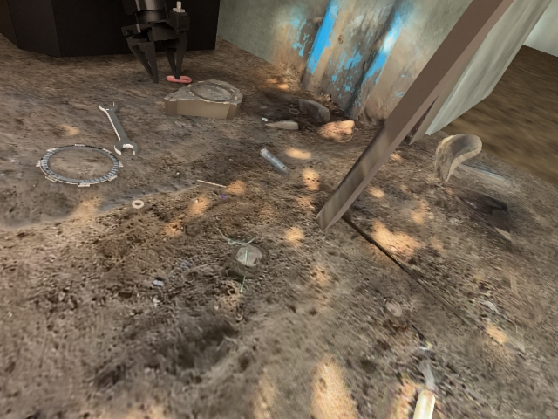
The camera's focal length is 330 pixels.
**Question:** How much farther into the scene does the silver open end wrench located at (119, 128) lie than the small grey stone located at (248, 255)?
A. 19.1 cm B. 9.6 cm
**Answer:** A.

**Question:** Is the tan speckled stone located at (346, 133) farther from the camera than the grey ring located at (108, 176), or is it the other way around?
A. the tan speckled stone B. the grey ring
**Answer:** A.

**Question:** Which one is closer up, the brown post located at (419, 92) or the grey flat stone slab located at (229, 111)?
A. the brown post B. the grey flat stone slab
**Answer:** A.

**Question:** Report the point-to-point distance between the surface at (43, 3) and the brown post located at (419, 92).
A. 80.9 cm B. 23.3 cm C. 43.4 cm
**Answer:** A.

